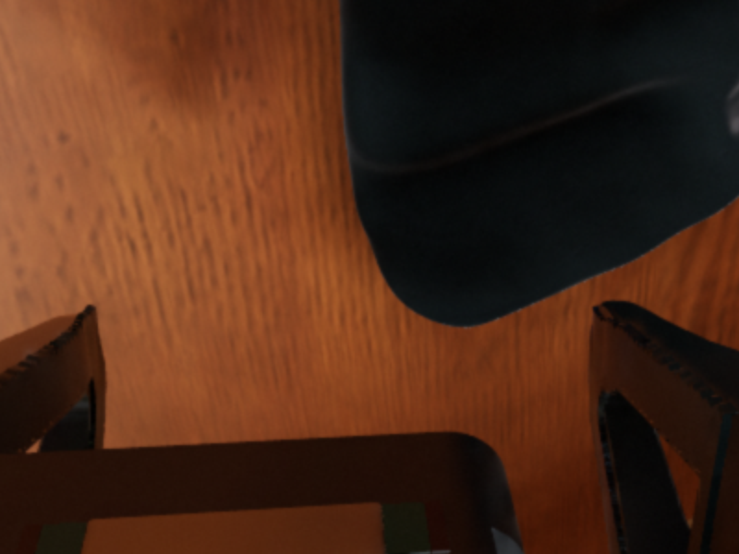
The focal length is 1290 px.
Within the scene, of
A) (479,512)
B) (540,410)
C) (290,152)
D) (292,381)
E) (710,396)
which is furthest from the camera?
(540,410)

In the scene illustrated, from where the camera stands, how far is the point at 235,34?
0.226m

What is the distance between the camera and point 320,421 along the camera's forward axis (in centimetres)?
29.9

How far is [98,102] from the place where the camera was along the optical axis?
0.222 m

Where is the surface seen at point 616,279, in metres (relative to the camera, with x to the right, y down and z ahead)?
(0.061, 0.001, 0.319)

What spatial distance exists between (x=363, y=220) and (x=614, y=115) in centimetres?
5.3

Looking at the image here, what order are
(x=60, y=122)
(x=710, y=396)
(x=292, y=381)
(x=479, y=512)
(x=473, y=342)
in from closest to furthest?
(x=479, y=512) < (x=710, y=396) < (x=60, y=122) < (x=292, y=381) < (x=473, y=342)

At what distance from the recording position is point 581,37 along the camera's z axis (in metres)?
0.225

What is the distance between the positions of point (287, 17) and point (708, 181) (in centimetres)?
9.1

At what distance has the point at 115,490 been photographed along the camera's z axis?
0.356 feet

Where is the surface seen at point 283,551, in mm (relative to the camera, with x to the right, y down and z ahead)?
(-7, 21, 100)

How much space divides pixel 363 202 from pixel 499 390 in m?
0.093

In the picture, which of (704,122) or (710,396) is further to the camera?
(704,122)

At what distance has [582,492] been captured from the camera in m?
0.372

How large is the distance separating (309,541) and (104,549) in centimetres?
1.6

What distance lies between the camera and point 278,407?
28.9 cm

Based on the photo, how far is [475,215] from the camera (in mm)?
249

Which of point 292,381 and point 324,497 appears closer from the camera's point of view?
point 324,497

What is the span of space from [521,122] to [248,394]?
0.301 feet

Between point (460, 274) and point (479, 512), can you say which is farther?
point (460, 274)

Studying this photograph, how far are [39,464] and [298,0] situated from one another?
0.134 metres

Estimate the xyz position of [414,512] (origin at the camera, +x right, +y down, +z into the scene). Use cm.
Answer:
(0.4, 1.9, 10.5)

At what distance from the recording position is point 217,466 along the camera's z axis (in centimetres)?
11.1
